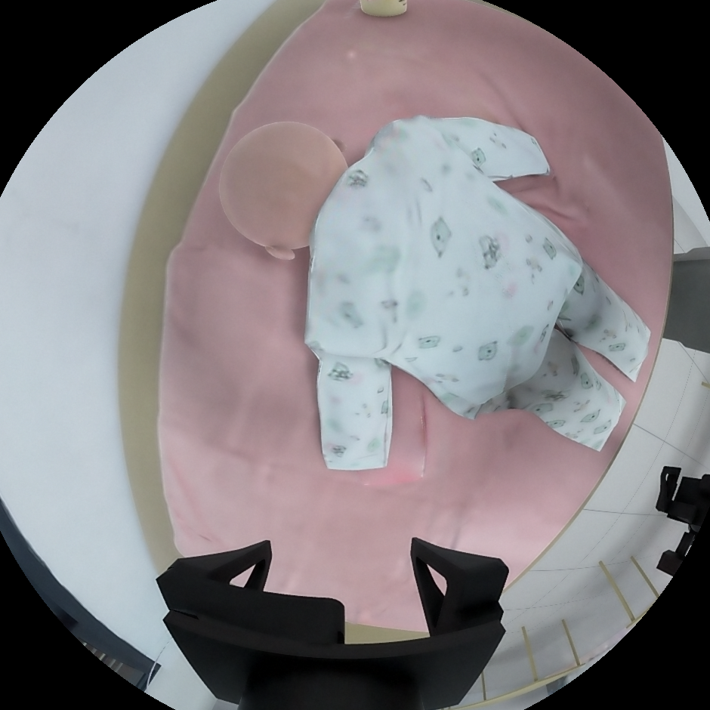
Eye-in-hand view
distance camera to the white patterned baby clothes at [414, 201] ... 15 centimeters.
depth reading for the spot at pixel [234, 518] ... 33 centimeters.
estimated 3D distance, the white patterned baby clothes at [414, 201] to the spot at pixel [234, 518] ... 46 centimeters.
